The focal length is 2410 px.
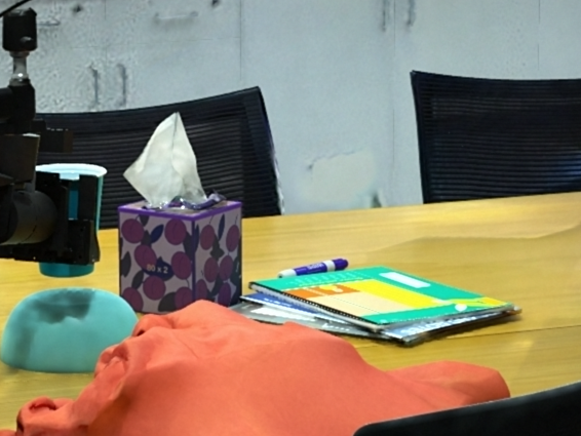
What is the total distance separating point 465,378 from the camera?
247.7 centimetres

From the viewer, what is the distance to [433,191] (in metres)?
3.80

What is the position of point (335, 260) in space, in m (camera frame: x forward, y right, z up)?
(3.167, 0.059, -0.055)

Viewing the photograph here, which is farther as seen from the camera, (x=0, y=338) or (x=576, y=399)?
(x=0, y=338)

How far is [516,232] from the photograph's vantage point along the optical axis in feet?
11.23

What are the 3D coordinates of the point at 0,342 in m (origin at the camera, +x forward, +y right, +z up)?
(2.747, -0.332, -0.142)

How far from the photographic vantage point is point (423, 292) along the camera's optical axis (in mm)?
2976

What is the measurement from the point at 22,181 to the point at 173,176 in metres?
0.40

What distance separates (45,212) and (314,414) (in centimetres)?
47.4

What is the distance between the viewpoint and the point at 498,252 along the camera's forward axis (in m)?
3.29

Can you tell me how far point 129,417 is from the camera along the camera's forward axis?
2.25 meters

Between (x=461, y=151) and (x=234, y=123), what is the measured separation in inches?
15.12

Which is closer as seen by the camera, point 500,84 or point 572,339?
point 572,339

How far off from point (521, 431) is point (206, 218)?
4.198 feet

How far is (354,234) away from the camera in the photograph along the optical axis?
11.193 ft

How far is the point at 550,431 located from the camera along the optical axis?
1682 millimetres

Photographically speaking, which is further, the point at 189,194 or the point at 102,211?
the point at 102,211

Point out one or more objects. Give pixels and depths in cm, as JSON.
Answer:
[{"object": "blue grey booklet", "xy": [280, 304], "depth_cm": 294.4}, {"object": "salmon red sweatshirt", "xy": [300, 392], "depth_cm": 230.0}, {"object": "green yellow booklet", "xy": [382, 305], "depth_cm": 290.0}, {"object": "teal bowl", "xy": [47, 322], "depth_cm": 268.3}]
